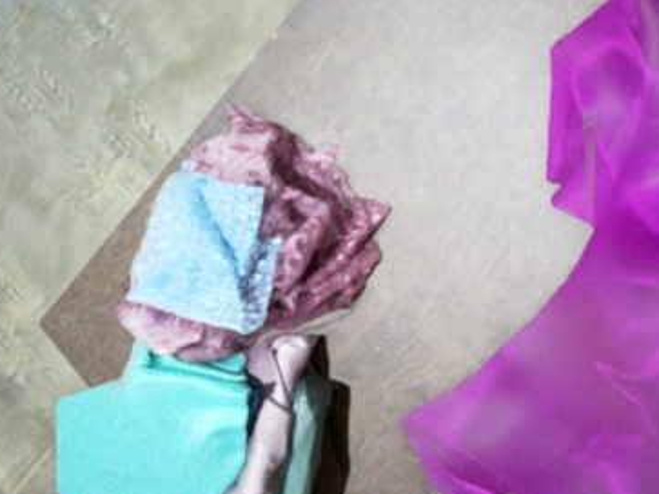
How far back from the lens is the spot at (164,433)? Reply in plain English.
Measured from the camera, the spot at (164,433) is 11.1 ft away.

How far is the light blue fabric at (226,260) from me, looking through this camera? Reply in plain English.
Relative to the camera, the light blue fabric at (226,260) sits at a depth of 10.9 ft.

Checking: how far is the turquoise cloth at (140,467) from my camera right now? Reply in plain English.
From where the picture was taken, the turquoise cloth at (140,467) is about 11.1 ft away.

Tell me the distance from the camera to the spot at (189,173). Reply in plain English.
The spot at (189,173) is at a depth of 11.1 ft.

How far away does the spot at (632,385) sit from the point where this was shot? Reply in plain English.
Looking through the camera, the spot at (632,385) is about 10.7 ft away.

